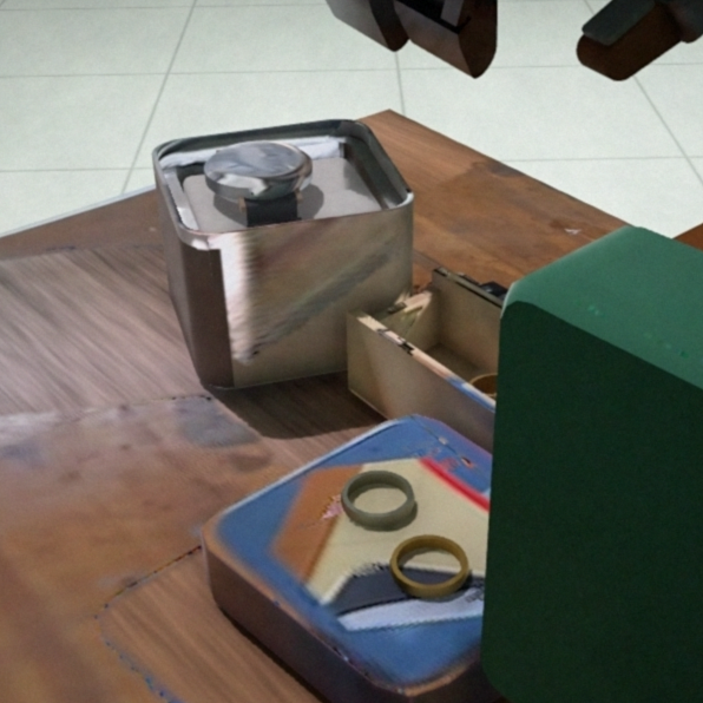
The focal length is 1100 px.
Query: Before the grasp: does the gold ring at (442, 591) fit within a 5 cm grip aperture? Answer yes or no.
Result: yes
Query: Is the width of the small ring at (406, 487) above 5 cm? Answer yes or no.
Result: no
Query: Need depth of the gold ring at (442, 591) from the camera. [centimetres]
Result: 29.3 cm
